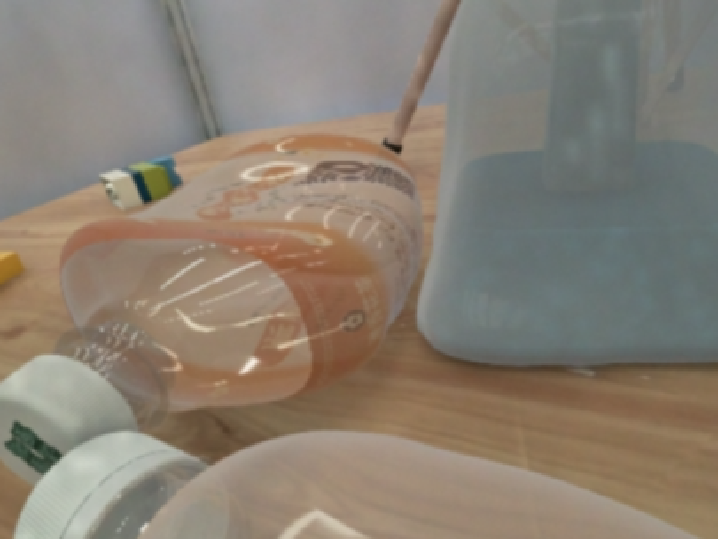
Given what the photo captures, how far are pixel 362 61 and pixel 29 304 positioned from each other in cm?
60.1

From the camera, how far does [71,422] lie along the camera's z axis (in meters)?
0.09

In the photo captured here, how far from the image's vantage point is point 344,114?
2.612 feet

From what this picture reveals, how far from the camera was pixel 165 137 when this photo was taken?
32.43 inches

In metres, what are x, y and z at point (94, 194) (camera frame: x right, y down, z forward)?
(-0.325, -0.093, 0.592)

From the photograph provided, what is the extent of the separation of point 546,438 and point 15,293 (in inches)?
13.17

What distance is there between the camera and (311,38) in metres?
0.76

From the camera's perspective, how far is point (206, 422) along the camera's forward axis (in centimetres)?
16.0

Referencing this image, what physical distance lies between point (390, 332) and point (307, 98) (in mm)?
703

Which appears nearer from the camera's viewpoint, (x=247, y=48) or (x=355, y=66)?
(x=355, y=66)

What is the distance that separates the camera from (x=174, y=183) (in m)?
0.52

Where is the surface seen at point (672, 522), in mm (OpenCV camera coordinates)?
(65, 53, 103)

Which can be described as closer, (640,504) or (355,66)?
(640,504)

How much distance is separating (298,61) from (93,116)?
0.32 metres

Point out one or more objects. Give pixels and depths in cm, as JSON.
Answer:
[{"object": "pink stand", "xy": [399, 130], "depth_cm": 38.2}]

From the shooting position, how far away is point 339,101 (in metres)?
0.79

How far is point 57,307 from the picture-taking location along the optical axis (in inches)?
10.95

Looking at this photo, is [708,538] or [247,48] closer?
[708,538]
